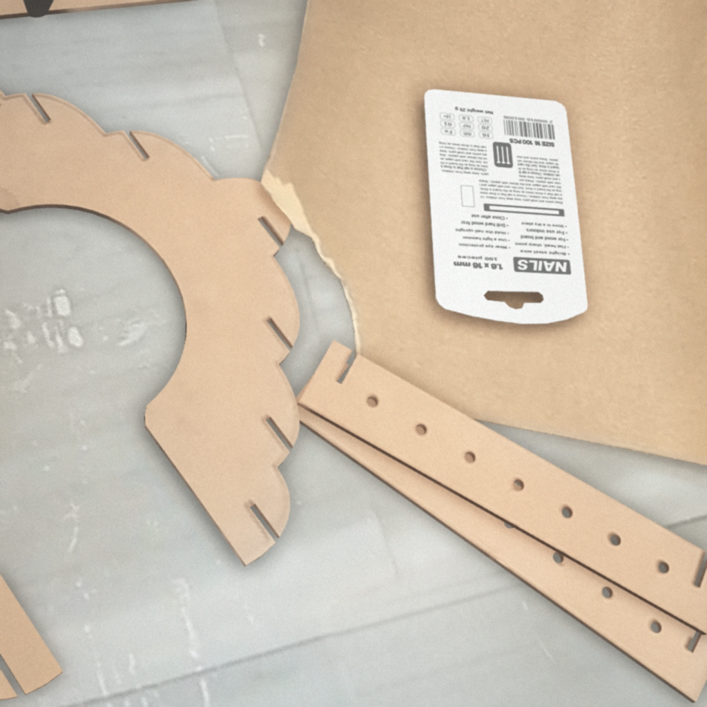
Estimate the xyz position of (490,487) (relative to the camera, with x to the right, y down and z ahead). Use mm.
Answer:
(58, 56, 508)

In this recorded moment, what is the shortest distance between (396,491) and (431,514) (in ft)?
0.056

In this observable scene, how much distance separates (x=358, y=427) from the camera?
50.4 centimetres

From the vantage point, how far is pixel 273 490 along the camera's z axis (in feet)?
1.585

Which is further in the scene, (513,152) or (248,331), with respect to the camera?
(513,152)

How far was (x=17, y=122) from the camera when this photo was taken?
1.720ft

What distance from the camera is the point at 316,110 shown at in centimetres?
55.9

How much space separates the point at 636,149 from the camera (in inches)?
23.68

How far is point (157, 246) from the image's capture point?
516mm

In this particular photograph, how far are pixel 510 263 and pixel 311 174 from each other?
0.099 meters

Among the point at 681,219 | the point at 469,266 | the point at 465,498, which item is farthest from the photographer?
the point at 681,219

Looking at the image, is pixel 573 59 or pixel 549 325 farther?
pixel 573 59

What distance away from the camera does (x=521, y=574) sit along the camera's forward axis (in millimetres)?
499

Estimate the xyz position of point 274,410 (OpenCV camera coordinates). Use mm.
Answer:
(-33, 23, 498)

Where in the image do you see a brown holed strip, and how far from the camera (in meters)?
(634, 614), 0.505 meters

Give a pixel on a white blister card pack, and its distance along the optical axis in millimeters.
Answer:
(477, 224), 552 millimeters

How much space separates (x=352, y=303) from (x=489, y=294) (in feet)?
0.214

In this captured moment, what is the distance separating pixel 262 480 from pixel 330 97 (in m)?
0.191

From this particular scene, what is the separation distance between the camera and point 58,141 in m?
0.525
